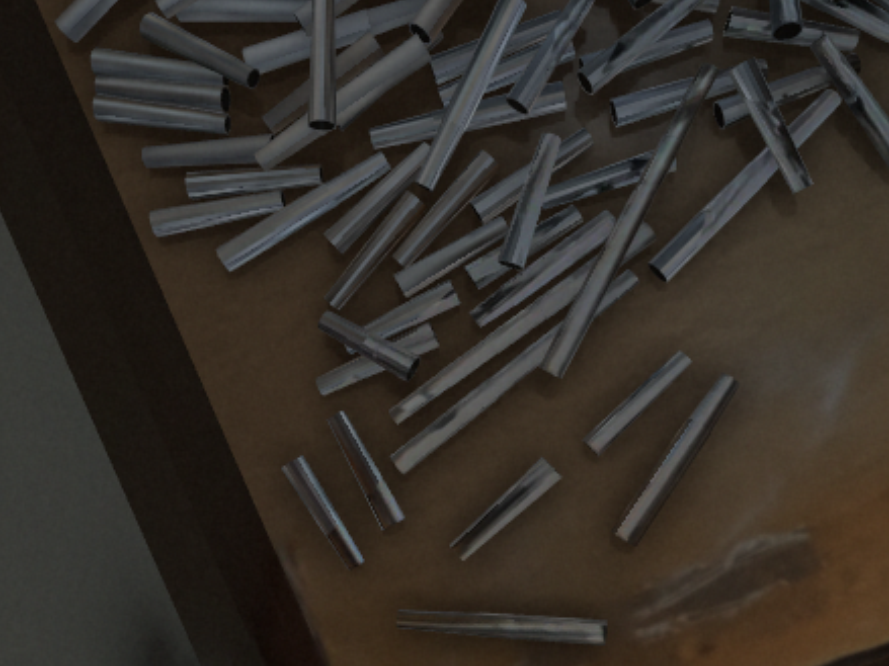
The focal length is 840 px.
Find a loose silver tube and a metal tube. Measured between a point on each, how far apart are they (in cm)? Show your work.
Loose silver tube: at (687, 452), depth ≈ 25.3 cm
Metal tube: at (375, 353), depth ≈ 25.3 cm
Offset in the image plane ≈ 9.8 cm
Depth offset = 25.3 − 25.3 = 0.0 cm
Distance = √(offset in the image plane² + depth offset²) = √(9.8² + 0.0²) = 9.8 cm
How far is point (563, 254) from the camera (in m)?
0.25
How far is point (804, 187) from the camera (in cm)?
24.2
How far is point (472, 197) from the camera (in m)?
0.26
